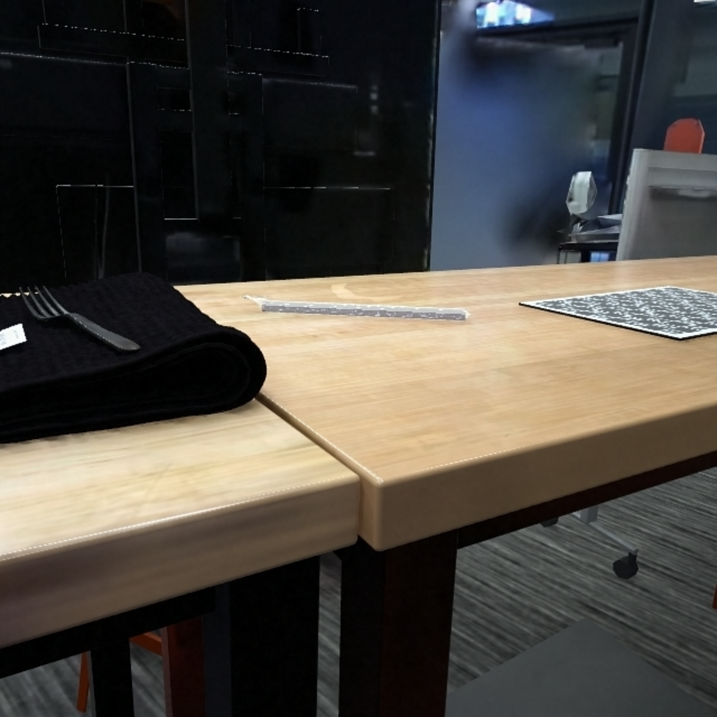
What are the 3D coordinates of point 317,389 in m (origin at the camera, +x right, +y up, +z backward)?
(-0.028, -0.021, -0.440)

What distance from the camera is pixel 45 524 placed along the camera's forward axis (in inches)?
10.34

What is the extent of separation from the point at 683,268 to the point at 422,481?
40.34 inches

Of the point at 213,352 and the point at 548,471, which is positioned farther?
the point at 213,352

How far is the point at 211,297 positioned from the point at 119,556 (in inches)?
20.86

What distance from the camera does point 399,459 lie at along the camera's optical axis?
331 millimetres

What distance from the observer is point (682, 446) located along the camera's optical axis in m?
0.427

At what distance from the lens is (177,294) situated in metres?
0.522

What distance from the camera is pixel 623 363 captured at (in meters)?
0.523

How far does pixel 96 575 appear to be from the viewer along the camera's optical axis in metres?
0.259

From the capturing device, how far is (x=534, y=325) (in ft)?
2.153

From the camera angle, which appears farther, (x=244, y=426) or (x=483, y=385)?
(x=483, y=385)

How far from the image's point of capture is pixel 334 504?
0.313 meters

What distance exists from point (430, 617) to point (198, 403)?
0.181m

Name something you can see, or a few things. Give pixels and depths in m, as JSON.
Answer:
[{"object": "calibration board", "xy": [698, 319], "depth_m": 0.686}, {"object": "long thin packet", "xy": [428, 313], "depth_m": 0.660}, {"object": "black fork", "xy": [105, 336], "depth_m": 0.401}]

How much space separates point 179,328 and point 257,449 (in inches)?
4.18

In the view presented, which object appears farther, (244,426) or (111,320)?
(111,320)

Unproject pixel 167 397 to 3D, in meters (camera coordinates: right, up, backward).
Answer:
(-0.112, -0.023, -0.381)
